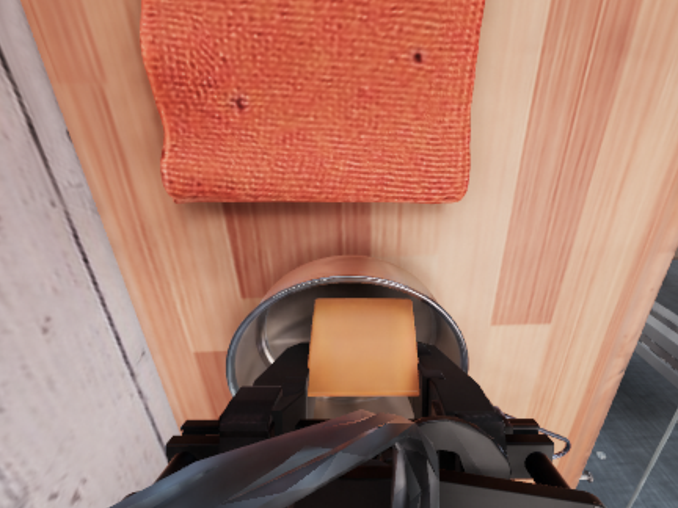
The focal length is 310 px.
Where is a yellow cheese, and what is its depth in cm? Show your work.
Location: (353, 351)
Edge pixels: (309, 347), (417, 347)
Span in pixels = 417 - 309 = 108 px
Real span ~ 3.8 cm
Depth = focal length * real span / span in pixels = 310 * 3.8 / 108 = 10.9 cm
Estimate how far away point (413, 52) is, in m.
0.102
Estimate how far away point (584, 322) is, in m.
0.157
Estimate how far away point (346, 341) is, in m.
0.110
